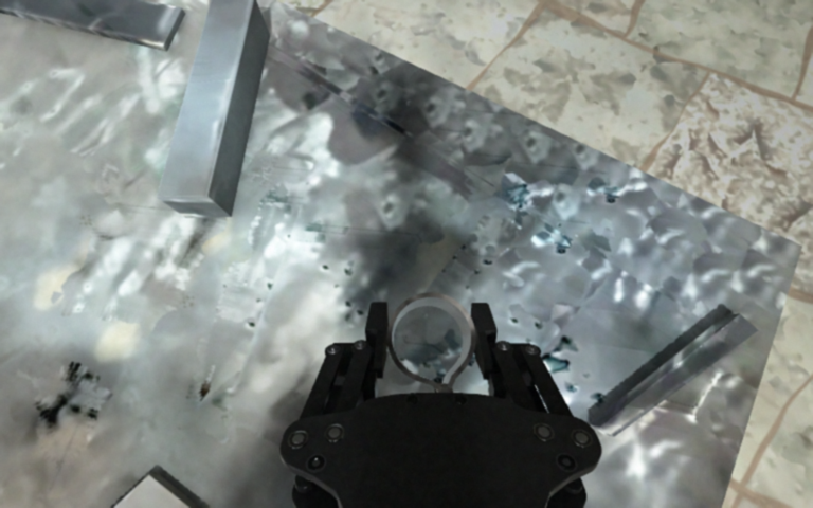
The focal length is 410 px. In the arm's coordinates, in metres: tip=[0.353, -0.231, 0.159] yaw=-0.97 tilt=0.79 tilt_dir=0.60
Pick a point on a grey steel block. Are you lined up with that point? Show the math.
Grey steel block: at (242, 50)
Going straight down, the gripper lands at: (420, 338)
Offset right in the picture ≈ -0.137 m
Offset up in the picture ≈ 0.207 m
Picture right, in the arm's axes = (cos(yaw), sin(yaw)) = (cos(-0.97), sin(-0.97)) = (0.565, -0.825)
Picture up, in the arm's axes = (-sin(yaw), cos(yaw)) = (0.825, 0.565)
Move = offset right * picture right + offset up * picture up = -0.137 * (0.565, -0.825) + 0.207 * (0.825, 0.565) = (0.093, 0.230) m
New position = tip + move = (0.353, -0.231) + (0.093, 0.230) = (0.446, -0.001) m
Distance to move = sqrt(0.093^2 + 0.230^2) = 0.248 m
Lined up (within 0.02 m)? 0.248 >= 0.02, so no
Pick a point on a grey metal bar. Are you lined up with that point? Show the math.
Grey metal bar: at (718, 338)
Going straight down, the gripper lands at: (420, 338)
Offset right in the picture ≈ 0.197 m
Offset up in the picture ≈ 0.003 m
Picture right, in the arm's axes = (cos(yaw), sin(yaw)) = (cos(-0.97), sin(-0.97)) = (0.565, -0.825)
Picture up, in the arm's axes = (-sin(yaw), cos(yaw)) = (0.825, 0.565)
Move = offset right * picture right + offset up * picture up = 0.197 * (0.565, -0.825) + 0.003 * (0.825, 0.565) = (0.114, -0.161) m
New position = tip + move = (0.353, -0.231) + (0.114, -0.161) = (0.467, -0.392) m
Distance to move = sqrt(0.114^2 + (-0.161)^2) = 0.197 m
Lined up (within 0.02 m)? 0.197 >= 0.02, so no
